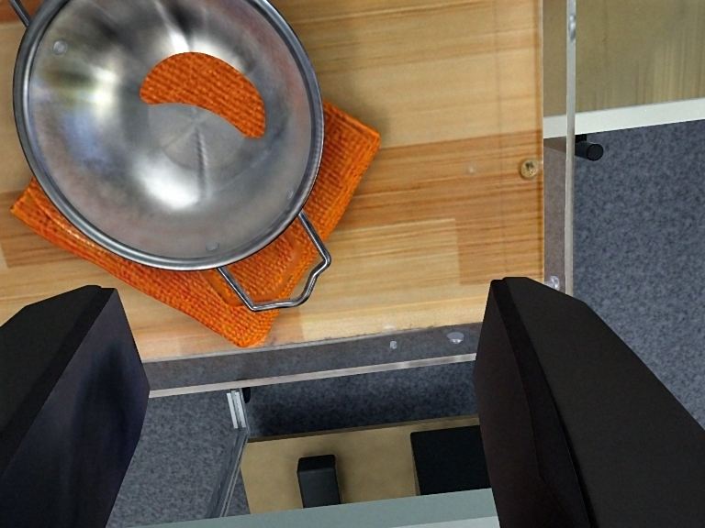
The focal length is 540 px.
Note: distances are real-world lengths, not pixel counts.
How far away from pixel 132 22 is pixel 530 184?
156mm

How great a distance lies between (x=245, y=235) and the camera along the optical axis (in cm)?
19.2

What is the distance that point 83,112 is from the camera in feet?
0.62

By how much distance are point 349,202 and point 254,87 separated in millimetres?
56

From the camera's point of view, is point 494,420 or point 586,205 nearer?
point 494,420

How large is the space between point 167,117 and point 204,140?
0.050 ft

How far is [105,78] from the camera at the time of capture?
188 mm

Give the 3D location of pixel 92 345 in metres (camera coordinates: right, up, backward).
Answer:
(-0.033, -0.010, -0.068)

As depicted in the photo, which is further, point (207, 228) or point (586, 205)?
point (586, 205)

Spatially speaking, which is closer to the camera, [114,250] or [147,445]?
[114,250]

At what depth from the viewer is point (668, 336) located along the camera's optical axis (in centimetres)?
90.1

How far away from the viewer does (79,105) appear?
0.611 feet

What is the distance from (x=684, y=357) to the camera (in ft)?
3.00

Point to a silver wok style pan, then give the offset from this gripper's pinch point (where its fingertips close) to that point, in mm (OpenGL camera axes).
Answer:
(125, 160), offset (-77, 48, -114)

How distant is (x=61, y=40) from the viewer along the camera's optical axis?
171mm

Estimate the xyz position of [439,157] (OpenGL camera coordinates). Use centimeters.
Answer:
(3.4, 4.2, -21.2)

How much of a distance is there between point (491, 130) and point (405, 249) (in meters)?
0.06

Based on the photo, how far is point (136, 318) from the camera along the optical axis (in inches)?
9.11
